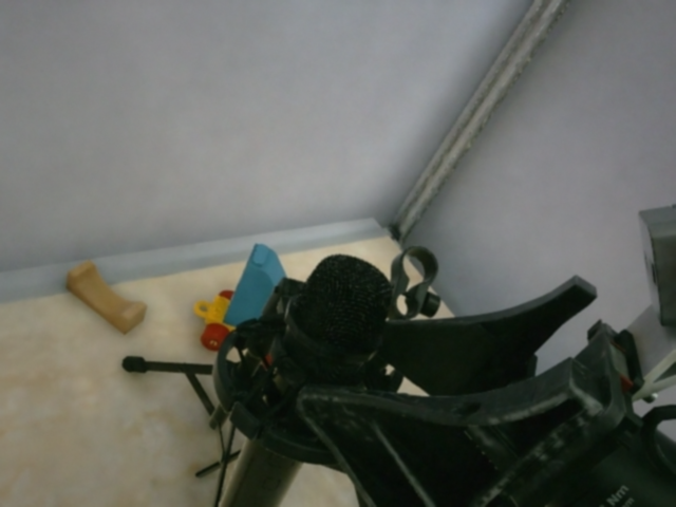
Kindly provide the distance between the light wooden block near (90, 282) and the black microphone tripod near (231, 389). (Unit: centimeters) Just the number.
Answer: 32.1
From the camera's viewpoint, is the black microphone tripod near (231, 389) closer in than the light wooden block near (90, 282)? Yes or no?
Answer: Yes
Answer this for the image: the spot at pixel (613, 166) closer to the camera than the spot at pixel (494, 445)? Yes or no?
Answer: No
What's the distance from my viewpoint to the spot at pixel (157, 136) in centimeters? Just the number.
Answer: 46.8
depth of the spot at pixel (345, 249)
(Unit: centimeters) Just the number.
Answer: 72.1
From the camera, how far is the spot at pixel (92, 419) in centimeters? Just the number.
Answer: 42.5
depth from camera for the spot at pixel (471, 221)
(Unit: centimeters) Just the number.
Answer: 75.4
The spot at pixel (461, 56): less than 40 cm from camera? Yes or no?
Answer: No
